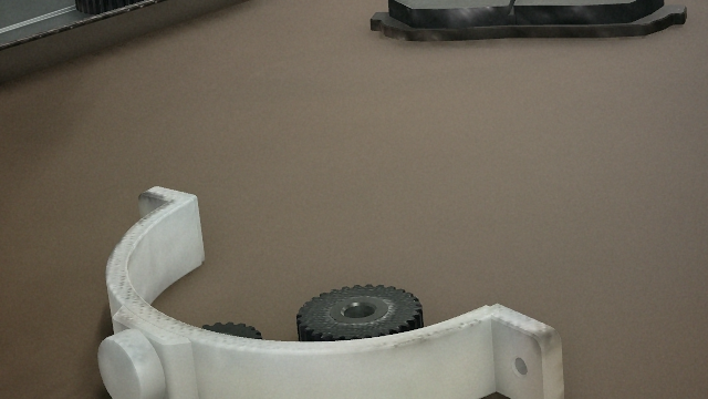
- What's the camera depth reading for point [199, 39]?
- ~30.0 inches.
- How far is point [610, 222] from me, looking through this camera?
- ~22.2 inches.
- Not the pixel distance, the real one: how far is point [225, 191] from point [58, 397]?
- ~5.3 inches.
